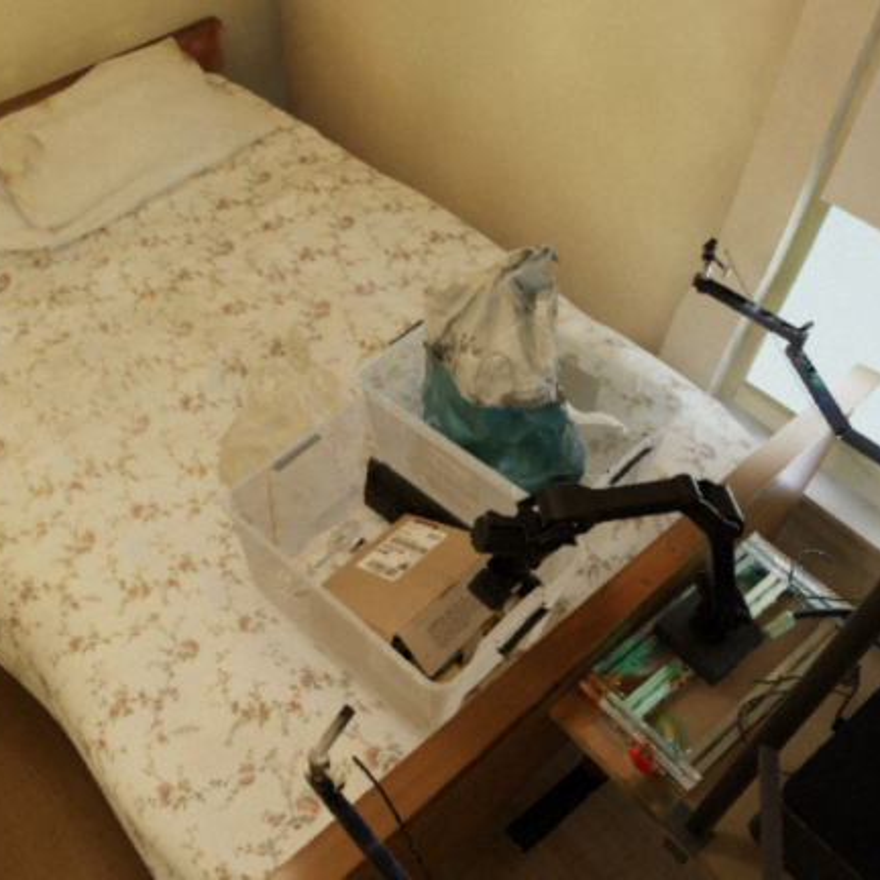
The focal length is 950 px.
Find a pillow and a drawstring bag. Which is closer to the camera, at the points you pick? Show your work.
Pillow: pixel (135, 145), depth ≈ 261.9 cm
Drawstring bag: pixel (498, 318), depth ≈ 181.1 cm
Comparison: 181.1 < 261.9
Closer: drawstring bag
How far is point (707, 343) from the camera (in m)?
2.42
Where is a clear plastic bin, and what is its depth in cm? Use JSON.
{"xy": [273, 536], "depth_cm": 185.1}
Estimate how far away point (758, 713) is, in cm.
166.8
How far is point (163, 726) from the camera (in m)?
1.68
